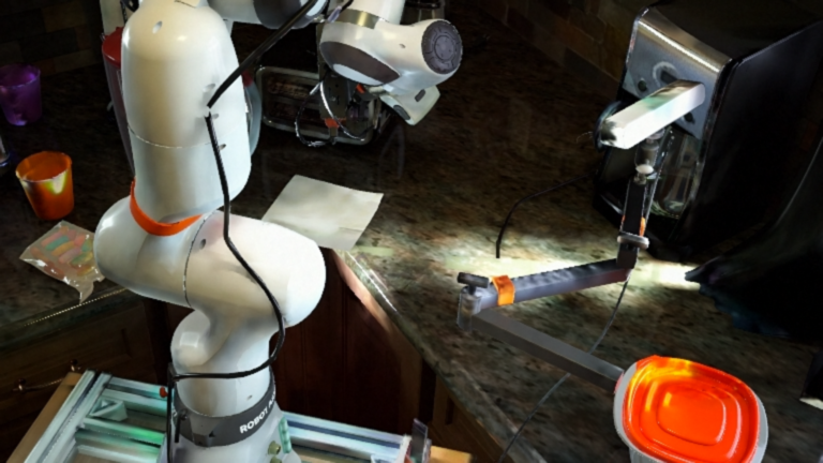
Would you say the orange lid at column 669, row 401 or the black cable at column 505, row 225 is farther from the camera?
The black cable
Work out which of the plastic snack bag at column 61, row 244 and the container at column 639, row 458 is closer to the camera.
The container
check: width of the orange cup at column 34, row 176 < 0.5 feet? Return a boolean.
True
